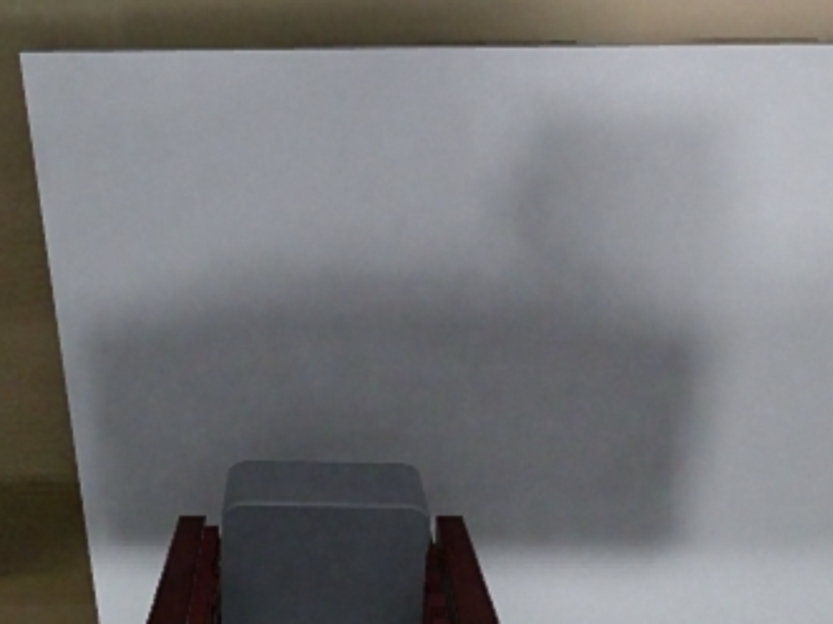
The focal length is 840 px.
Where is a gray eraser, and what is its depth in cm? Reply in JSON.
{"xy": [313, 587], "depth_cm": 11.4}
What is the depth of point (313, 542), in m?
0.112
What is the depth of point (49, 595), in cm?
15.8
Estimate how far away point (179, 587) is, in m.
0.109
